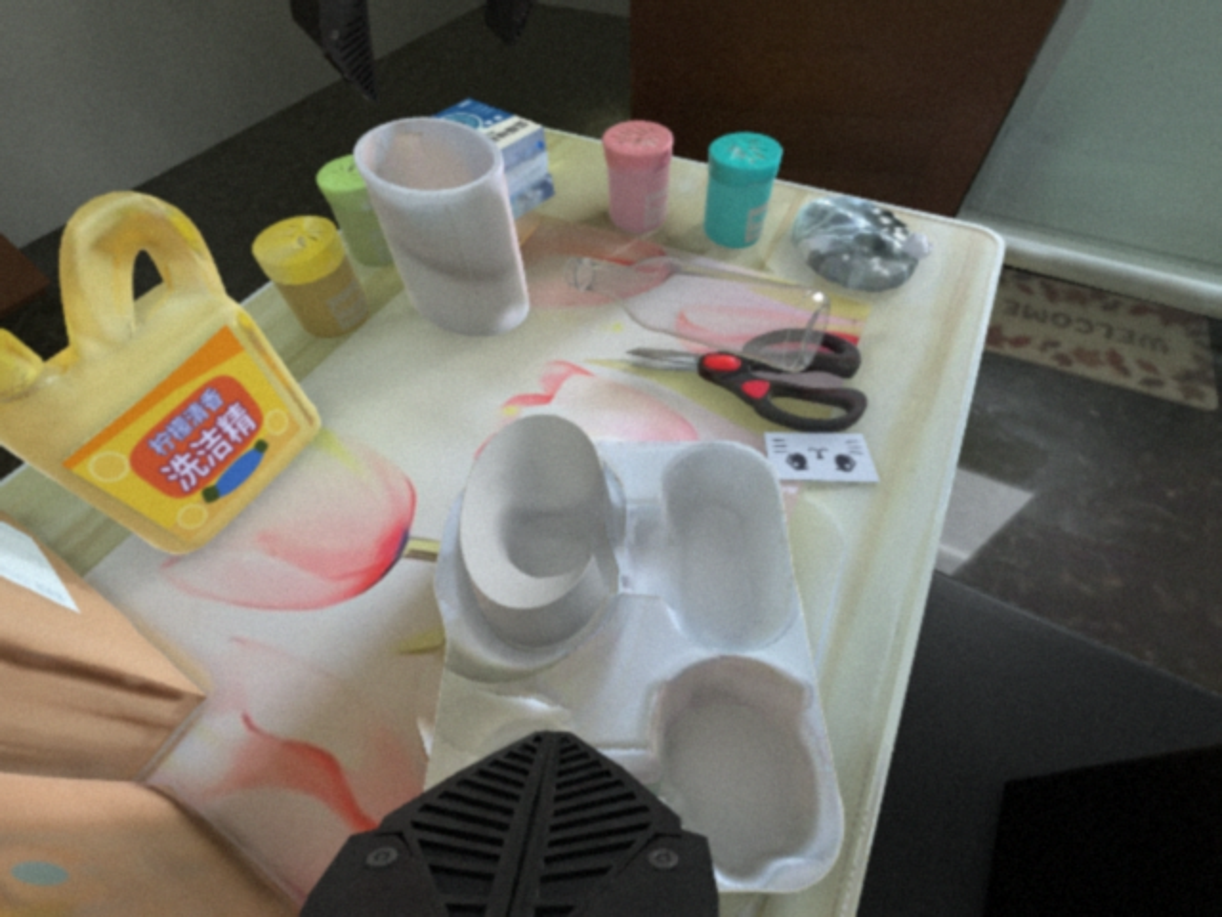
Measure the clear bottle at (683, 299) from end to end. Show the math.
Actual size ≈ 22.2 cm
Edge pixels: (563, 270), (824, 335)
Apparent size = √((824 − 563)² + (335 − 270)²) = 269 px
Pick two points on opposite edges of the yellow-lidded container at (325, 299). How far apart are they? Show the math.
Actual size ≈ 5.9 cm
Edge pixels: (294, 315), (360, 282)
Apparent size = √((360 − 294)² + (315 − 282)²) = 74 px
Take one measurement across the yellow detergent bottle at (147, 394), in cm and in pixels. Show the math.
Actual size ≈ 13.9 cm
Edge pixels: (80, 498), (221, 283)
Apparent size = √((221 − 80)² + (498 − 283)²) = 257 px
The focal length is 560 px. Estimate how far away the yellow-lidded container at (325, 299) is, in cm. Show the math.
Distance from the camera = focal length × actual size ÷ apparent size = 560 × 5.9 ÷ 74 = 44.6 cm
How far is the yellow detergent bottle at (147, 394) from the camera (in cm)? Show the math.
Distance from the camera = focal length × actual size ÷ apparent size = 560 × 13.9 ÷ 257 = 30.3 cm
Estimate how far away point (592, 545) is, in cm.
34.0
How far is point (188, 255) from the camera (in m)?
0.308
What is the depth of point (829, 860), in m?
0.223
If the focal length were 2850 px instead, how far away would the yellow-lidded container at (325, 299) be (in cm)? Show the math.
Distance from the camera = focal length × actual size ÷ apparent size = 2850 × 5.9 ÷ 74 = 227.2 cm
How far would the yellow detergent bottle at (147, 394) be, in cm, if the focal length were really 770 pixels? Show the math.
Distance from the camera = focal length × actual size ÷ apparent size = 770 × 13.9 ÷ 257 = 41.6 cm
